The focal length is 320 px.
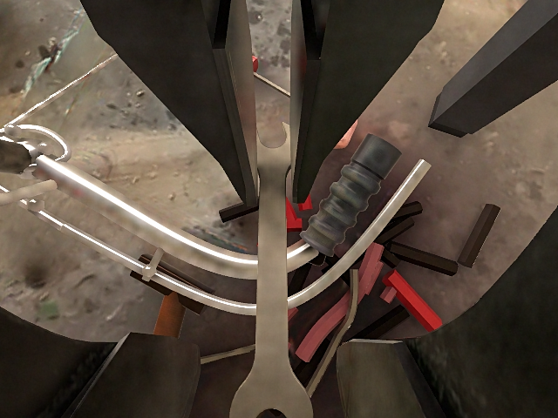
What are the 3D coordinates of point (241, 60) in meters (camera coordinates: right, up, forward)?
(-0.011, 0.042, 0.091)

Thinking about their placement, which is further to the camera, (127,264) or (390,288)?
(390,288)

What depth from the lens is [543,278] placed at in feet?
0.09

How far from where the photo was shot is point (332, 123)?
0.282ft

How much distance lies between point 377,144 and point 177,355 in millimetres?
208

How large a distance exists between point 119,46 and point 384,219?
0.626ft

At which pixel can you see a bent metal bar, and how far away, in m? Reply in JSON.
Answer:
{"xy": [346, 320], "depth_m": 0.290}

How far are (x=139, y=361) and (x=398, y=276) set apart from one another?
0.29 m

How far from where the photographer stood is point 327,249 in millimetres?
260

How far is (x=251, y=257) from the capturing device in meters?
0.26

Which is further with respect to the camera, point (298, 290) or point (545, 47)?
point (298, 290)

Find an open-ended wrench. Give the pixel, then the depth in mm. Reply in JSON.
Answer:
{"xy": [258, 387], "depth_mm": 96}

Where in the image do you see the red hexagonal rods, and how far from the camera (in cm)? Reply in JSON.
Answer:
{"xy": [310, 347], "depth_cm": 29.1}

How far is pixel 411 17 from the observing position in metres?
0.06

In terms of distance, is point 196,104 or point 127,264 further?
point 127,264

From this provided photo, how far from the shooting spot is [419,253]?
1.043ft

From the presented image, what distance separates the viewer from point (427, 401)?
4.5 centimetres

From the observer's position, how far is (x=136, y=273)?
296 mm

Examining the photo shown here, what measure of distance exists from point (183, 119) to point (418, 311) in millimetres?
299

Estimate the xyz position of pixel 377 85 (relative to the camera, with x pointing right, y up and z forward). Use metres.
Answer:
(0.023, 0.029, 0.076)
